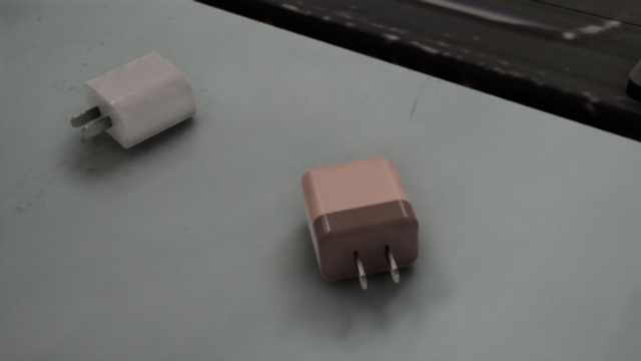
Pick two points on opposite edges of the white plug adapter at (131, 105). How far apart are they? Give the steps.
Physical size ≈ 4.2 cm
Edges: (114, 70), (148, 138)
Apparent size = √((148 - 114)² + (138 - 70)²) = 76 px
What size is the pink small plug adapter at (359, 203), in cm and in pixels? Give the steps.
Physical size ≈ 4.9 cm
Edges: (351, 161), (372, 272)
Apparent size = √((372 - 351)² + (272 - 161)²) = 113 px
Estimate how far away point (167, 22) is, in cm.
49.1
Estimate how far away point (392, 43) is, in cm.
44.6
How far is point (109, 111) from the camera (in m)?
0.379
